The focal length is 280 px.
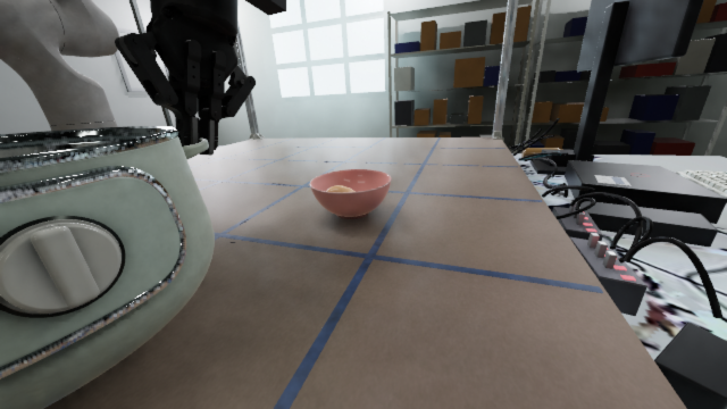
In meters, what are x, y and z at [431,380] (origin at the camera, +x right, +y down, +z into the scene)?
(0.047, 0.122, 0.193)

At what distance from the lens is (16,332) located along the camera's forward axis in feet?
0.384

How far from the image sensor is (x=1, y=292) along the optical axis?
0.109 meters

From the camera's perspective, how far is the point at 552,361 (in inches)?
7.90

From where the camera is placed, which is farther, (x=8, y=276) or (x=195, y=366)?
(x=195, y=366)

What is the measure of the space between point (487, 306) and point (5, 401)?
0.305 metres

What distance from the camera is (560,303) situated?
0.253 m

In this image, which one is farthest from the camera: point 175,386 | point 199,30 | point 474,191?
point 474,191

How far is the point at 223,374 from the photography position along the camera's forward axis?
8.09 inches

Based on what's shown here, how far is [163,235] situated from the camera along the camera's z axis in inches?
6.66

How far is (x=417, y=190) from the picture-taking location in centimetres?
56.6

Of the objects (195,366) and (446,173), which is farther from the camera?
(446,173)

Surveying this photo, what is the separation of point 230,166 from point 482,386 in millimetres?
883

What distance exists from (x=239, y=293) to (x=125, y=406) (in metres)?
0.116

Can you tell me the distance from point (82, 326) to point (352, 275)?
0.709 feet

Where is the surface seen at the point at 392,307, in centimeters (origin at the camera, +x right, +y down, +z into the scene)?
(2.7, 9.7, 26.0)

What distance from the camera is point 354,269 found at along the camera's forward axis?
32.0 centimetres

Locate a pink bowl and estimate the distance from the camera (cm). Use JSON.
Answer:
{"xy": [352, 206], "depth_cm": 40.7}
